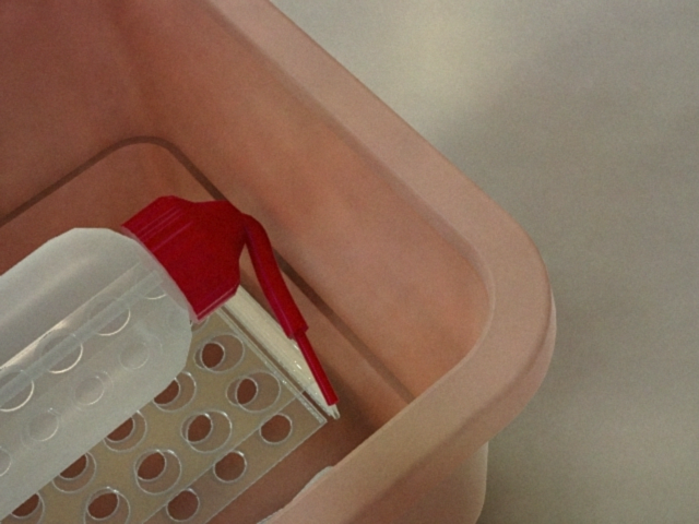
- Given point 534,493 and point 546,75, return the one closer to the camera.
[A] point 546,75 [B] point 534,493
- B
- What is the depth value of point 697,414?
[A] 37.5 cm [B] 11.5 cm [C] 67.6 cm [D] 20.8 cm
- A
- Is point 291,261 nearer to the point the photo was taken from than point 475,223?
[A] Yes [B] No
- B
- Depth to point 334,428, please.
[A] 38.6 cm [B] 16.1 cm [C] 25.0 cm [D] 59.7 cm
- A
